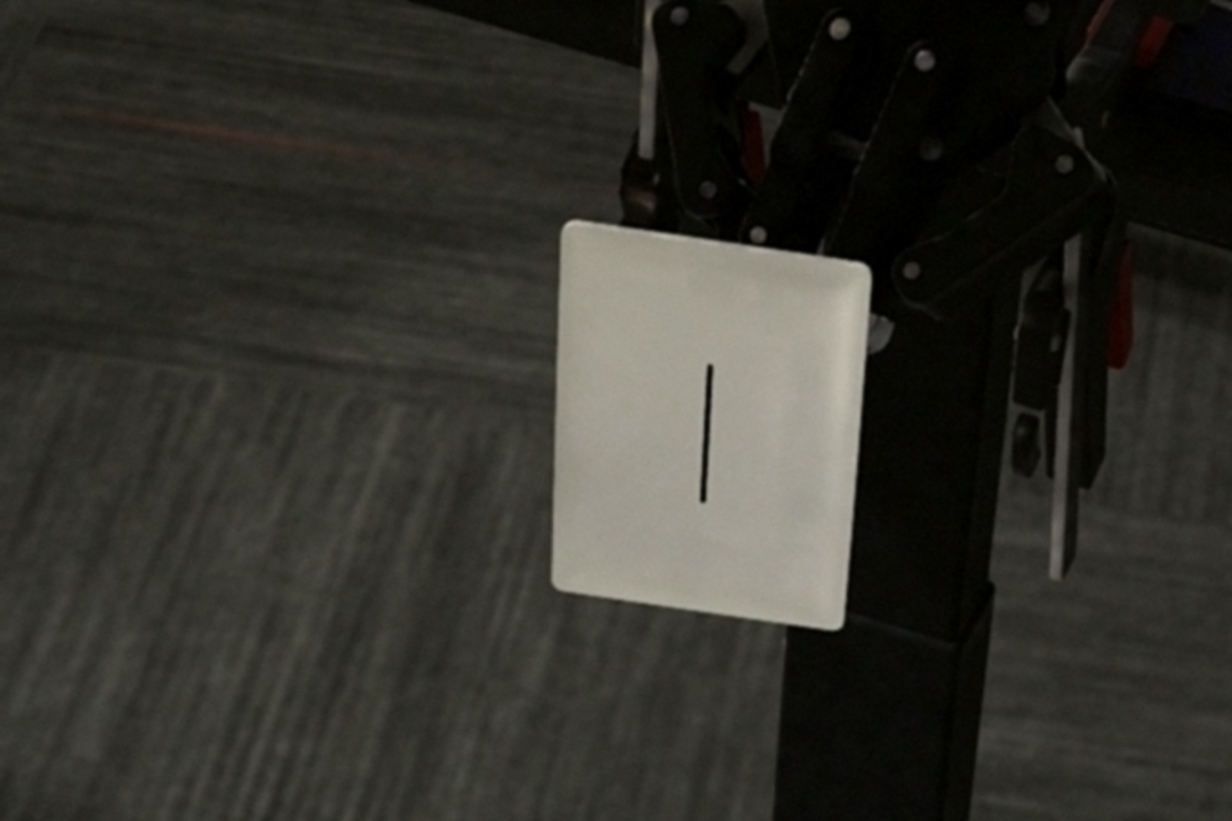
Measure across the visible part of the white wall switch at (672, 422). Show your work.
True size ≈ 7.6 cm
Edge pixels: (556, 413), (858, 437)
Apparent size = √((858 − 556)² + (437 − 413)²) = 303 px
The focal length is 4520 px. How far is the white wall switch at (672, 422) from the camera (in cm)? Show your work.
Depth = focal length × true size / apparent size = 4520 × 7.6 / 303 = 113.4 cm
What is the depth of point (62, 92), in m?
2.959
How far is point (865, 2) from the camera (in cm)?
116.6
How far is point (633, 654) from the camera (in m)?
2.624
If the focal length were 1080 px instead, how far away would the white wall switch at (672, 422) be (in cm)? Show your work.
Depth = focal length × true size / apparent size = 1080 × 7.6 / 303 = 27.1 cm
